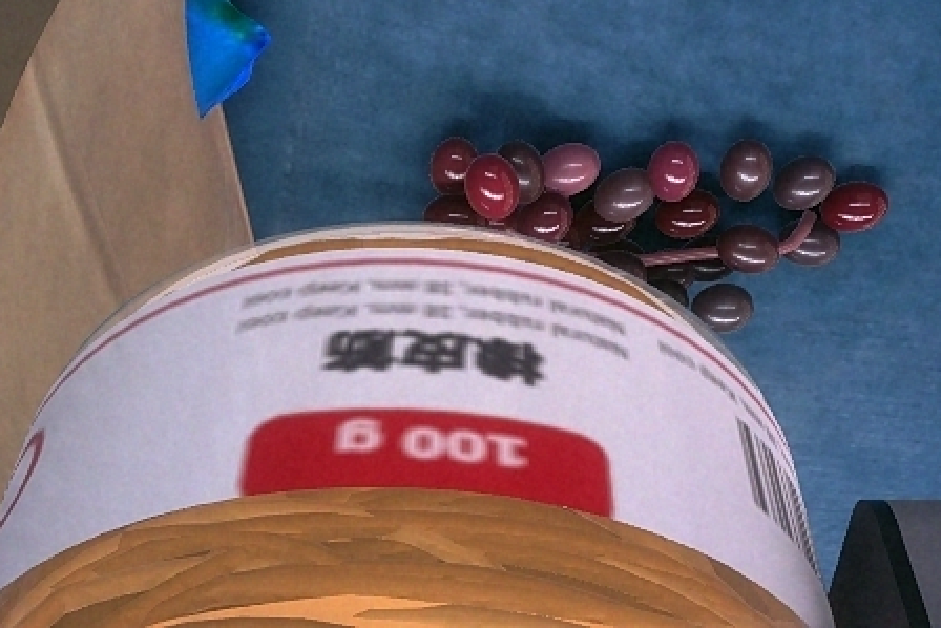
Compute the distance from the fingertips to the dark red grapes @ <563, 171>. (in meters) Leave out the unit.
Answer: 0.285
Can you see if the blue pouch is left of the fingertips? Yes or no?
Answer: yes
